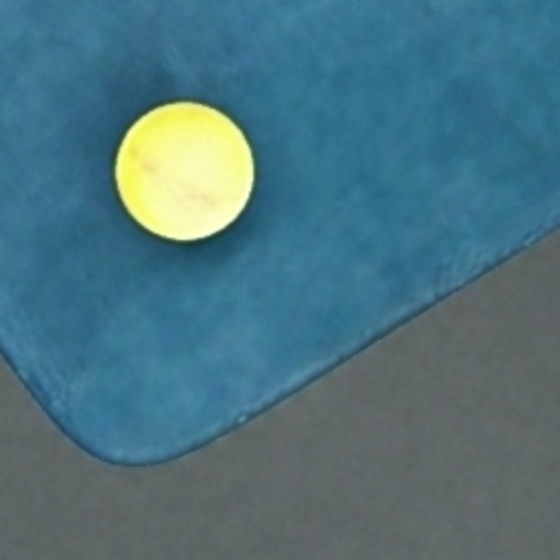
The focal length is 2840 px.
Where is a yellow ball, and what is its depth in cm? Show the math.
Location: (196, 163)
Endpoints: (135, 122), (233, 219)
Size in the image = sqrt((233 - 135)^2 + (219 - 122)^2) = 138 px
True size: about 6.3 cm
Depth = focal length * true size / size in the image = 2840 * 6.3 / 138 = 129.7 cm
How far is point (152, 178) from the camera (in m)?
1.280
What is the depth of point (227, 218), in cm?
129.6
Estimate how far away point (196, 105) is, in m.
1.302
